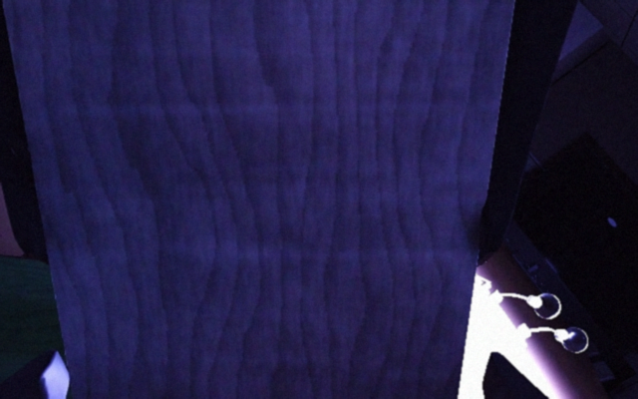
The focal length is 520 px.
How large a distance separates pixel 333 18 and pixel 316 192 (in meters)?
0.026

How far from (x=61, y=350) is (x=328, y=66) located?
8.23 inches

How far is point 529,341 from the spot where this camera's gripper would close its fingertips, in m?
1.984

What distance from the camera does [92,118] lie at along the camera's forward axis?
0.255ft

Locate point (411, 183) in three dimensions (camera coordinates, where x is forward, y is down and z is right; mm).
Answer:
(82, -3, 15)

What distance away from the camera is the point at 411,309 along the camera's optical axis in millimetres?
91

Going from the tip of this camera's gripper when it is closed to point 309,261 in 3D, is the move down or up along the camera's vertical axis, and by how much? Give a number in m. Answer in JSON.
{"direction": "up", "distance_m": 0.026}

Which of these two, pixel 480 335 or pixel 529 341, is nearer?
pixel 480 335

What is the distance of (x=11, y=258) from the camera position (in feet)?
0.780

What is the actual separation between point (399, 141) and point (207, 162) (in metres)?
0.030

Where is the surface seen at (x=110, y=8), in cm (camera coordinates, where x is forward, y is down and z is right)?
(7.3, -2.7, -2.9)

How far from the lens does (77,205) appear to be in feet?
0.271

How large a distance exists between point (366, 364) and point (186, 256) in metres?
0.038

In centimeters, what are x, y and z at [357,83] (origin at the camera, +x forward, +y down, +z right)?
(7.7, -1.7, 0.6)

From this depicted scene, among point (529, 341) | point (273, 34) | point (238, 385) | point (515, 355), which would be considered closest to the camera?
point (273, 34)

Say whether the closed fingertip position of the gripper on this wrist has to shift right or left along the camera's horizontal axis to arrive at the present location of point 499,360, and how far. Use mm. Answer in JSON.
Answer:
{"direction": "right", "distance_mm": 44}

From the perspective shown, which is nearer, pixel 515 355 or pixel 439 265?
pixel 439 265

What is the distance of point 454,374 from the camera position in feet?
0.314

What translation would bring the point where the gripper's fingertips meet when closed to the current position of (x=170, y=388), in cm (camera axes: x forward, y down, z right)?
(-1.1, -0.2, -2.0)

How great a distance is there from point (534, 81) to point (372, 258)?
39mm

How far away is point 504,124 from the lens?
3.32 inches

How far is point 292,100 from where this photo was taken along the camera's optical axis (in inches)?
3.05

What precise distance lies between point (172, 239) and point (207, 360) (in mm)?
24

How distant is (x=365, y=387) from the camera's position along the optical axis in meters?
0.096

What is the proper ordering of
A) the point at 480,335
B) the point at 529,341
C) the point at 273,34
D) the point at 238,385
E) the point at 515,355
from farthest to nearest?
the point at 529,341 → the point at 515,355 → the point at 480,335 → the point at 238,385 → the point at 273,34

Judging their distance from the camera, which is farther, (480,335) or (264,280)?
(480,335)

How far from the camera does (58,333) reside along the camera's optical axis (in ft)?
0.762
